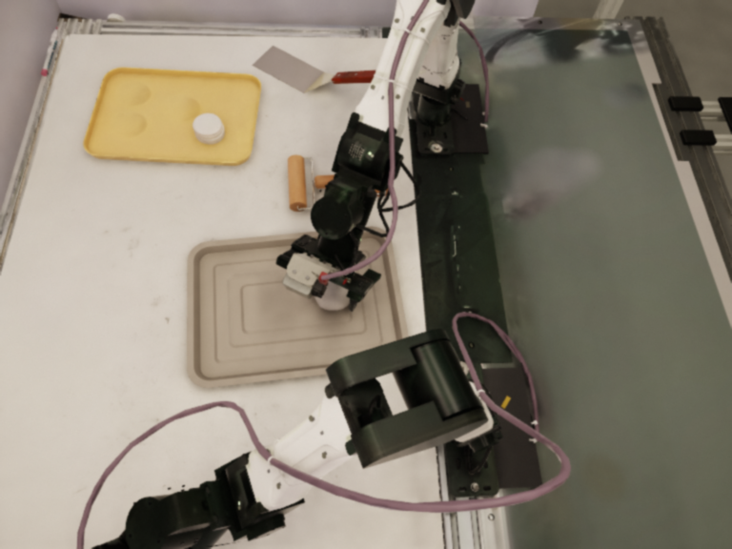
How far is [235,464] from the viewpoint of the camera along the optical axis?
0.626 metres

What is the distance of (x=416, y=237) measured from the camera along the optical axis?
1.032 meters

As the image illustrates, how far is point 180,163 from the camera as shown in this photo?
108.2cm

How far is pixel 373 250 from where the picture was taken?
101.6 centimetres

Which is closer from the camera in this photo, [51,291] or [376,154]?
[376,154]

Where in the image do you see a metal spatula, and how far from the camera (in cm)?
(303, 78), 119.2 cm

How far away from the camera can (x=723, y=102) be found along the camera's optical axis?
121.0 centimetres

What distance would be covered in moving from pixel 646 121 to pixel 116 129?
3.455 ft

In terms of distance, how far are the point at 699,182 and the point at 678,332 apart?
33.7cm

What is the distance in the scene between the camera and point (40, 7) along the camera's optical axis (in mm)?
1176

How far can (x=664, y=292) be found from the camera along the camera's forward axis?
1.003 meters

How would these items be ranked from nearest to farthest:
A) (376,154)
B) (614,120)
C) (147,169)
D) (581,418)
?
1. (376,154)
2. (581,418)
3. (147,169)
4. (614,120)

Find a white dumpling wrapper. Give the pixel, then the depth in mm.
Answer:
[205,126], 1085 mm

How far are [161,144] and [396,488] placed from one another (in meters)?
0.750

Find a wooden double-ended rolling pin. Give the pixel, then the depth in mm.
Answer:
(296, 187), 1032 mm

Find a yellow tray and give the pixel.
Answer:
(123, 124)

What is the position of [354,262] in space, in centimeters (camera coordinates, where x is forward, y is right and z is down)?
(80.5, -1.7, -1.7)

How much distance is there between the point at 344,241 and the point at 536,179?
472 mm

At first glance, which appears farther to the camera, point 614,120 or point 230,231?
point 614,120

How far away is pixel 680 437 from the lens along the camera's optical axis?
888 millimetres

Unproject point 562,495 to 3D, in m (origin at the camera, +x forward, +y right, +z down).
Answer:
(0.842, 0.286, 0.321)
